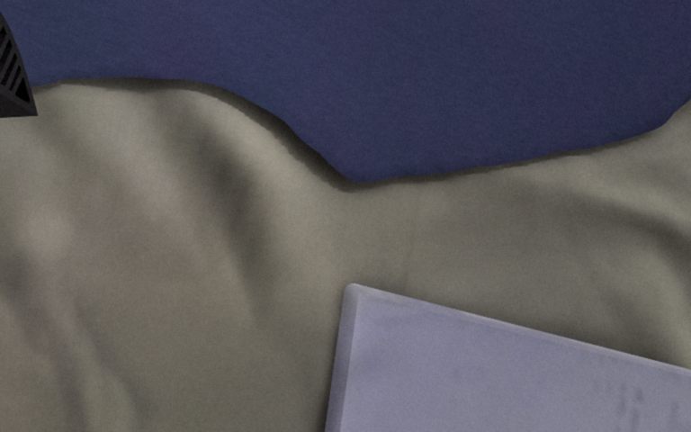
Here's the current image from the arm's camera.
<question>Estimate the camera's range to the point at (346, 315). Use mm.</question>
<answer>358 millimetres.</answer>
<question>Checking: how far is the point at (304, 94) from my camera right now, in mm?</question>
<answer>353 millimetres.</answer>
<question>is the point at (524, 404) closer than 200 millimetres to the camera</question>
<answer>No.</answer>
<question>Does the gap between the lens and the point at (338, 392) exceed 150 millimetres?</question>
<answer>Yes.</answer>
